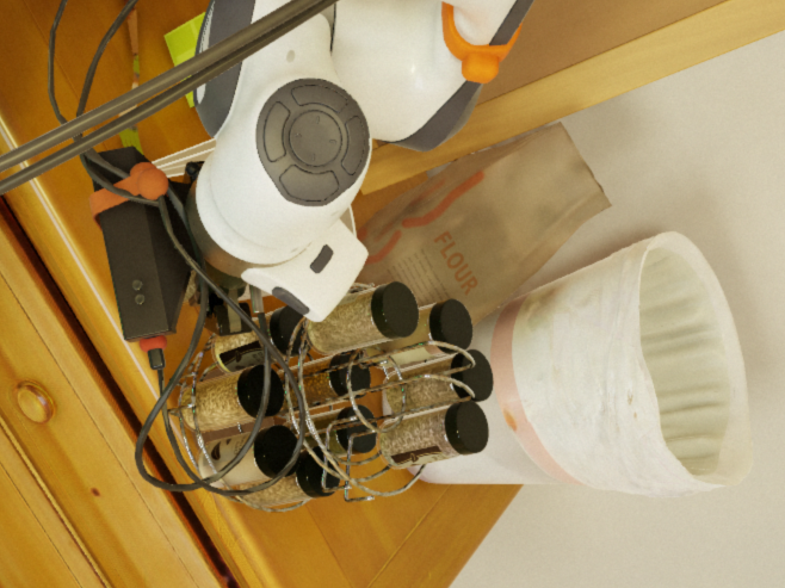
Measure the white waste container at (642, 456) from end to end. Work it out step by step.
Real size: about 22.4 cm
Edges: (591, 265), (649, 497)
Apparent size = sqrt((649 - 591)^2 + (497 - 265)^2) = 239 px
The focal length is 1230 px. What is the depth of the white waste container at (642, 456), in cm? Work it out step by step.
Distance = focal length * real size / apparent size = 1230 * 22.4 / 239 = 115.3 cm
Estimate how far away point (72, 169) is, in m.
1.031
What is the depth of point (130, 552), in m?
1.266
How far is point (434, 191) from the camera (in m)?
1.169
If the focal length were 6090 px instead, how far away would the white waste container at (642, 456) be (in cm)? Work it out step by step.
Distance = focal length * real size / apparent size = 6090 * 22.4 / 239 = 570.8 cm
